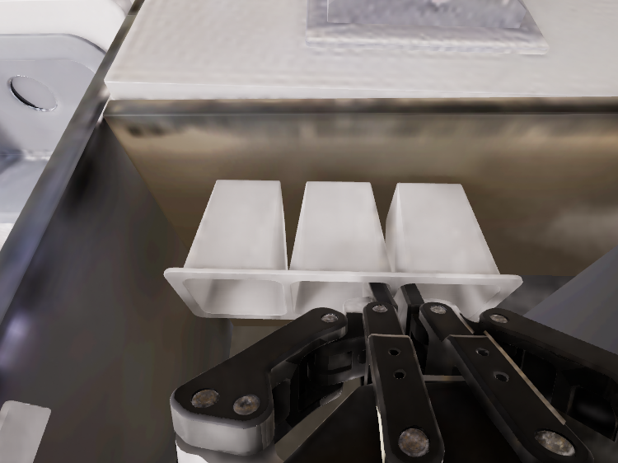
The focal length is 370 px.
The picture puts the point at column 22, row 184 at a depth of 366 millimetres.
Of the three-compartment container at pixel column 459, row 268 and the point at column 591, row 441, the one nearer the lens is the point at column 591, row 441.
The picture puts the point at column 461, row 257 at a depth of 146 millimetres.
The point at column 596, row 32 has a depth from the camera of 179 millimetres.
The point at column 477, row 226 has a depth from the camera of 156 millimetres.
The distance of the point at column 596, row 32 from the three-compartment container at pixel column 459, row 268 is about 142 millimetres.
